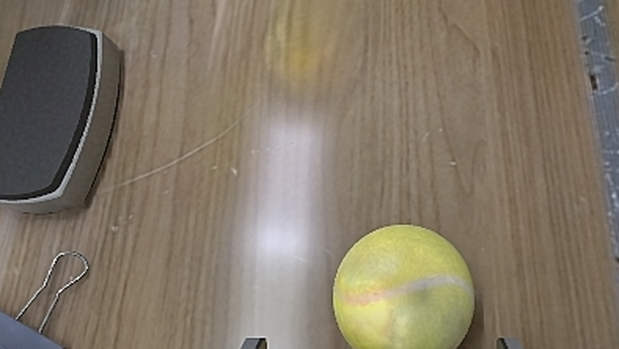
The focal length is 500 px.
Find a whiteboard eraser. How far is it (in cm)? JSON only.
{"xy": [46, 95], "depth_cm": 28.8}
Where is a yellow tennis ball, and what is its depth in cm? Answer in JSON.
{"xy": [421, 321], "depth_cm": 20.7}
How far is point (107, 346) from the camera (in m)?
0.266
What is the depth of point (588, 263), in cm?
27.6
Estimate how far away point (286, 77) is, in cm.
32.0
